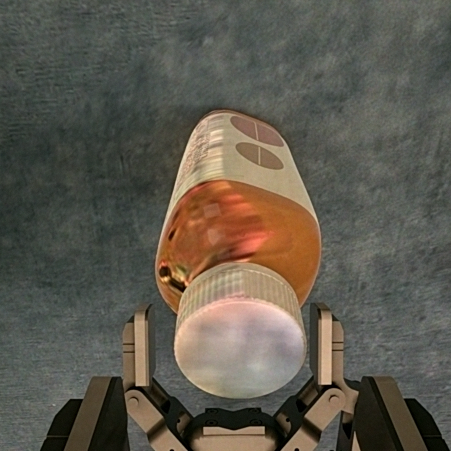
In the gripper's forward direction, the gap from the tips to pixel <168, 248> measures 5.5 cm.
For pointing at pixel <257, 414>, the required shift in the wrist image is down.
For the fingers to point right at pixel <168, 248>, the wrist-cam view says move up.
